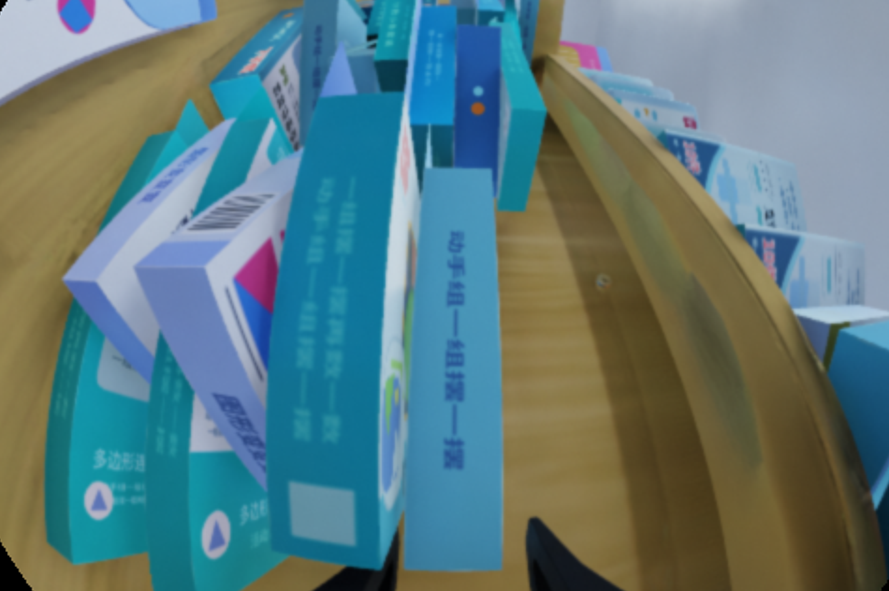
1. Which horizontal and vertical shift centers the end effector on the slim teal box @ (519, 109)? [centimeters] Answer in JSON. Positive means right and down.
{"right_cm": 3, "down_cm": -16}
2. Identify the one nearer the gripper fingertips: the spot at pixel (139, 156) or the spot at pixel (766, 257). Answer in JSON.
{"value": "spot at pixel (139, 156)"}
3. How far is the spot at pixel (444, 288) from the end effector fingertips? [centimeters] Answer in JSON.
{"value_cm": 8}
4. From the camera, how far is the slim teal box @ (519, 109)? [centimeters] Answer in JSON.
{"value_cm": 17}
